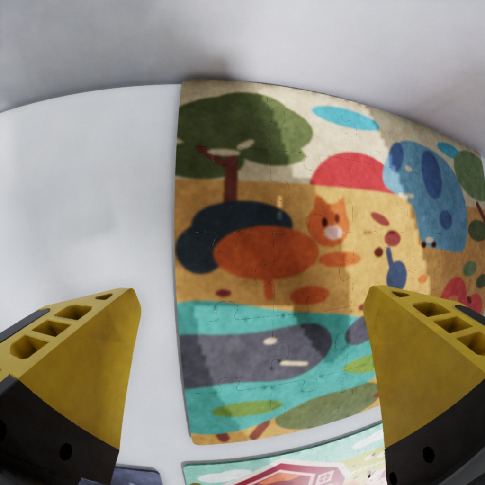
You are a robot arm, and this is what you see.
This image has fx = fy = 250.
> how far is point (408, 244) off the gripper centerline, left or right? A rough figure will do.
The side offset from the fingertips to point (408, 244) works out to 11 centimetres to the right.
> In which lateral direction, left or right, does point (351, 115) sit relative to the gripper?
Point (351, 115) is positioned to the gripper's right.
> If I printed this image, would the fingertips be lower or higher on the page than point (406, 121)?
In the image, the fingertips appear lower than point (406, 121).
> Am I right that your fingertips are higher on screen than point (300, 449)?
Yes.
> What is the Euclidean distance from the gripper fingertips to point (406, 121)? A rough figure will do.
Point (406, 121) is located 19 centimetres from the end effector's fingertips.
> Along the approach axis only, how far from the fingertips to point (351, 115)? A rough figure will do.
The forward offset of point (351, 115) from the gripper's fingertips along the tool axis is 10 centimetres.
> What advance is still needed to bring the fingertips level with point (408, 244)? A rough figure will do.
Along the tool axis, point (408, 244) sits beyond the tool tip by 6 centimetres.
